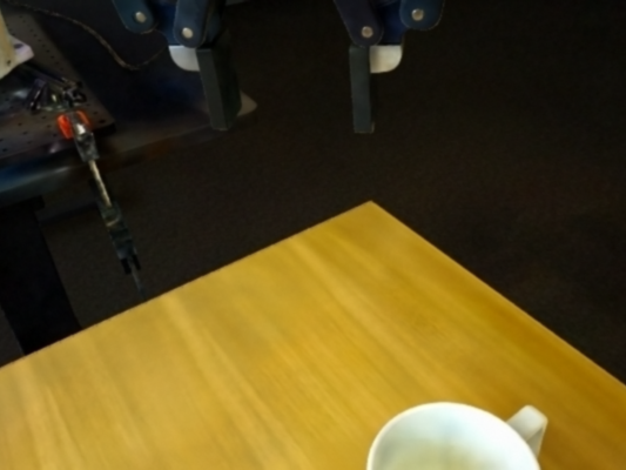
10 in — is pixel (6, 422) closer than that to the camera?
No.
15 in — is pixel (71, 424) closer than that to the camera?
No.
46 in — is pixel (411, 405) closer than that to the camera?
Yes.
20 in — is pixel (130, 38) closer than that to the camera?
No.
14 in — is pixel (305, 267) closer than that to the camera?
No.
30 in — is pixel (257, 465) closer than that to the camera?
Yes.
